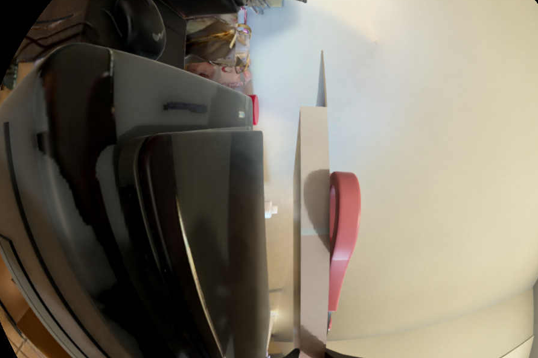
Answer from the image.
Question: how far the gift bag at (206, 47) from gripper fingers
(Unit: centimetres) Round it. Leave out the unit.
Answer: 37

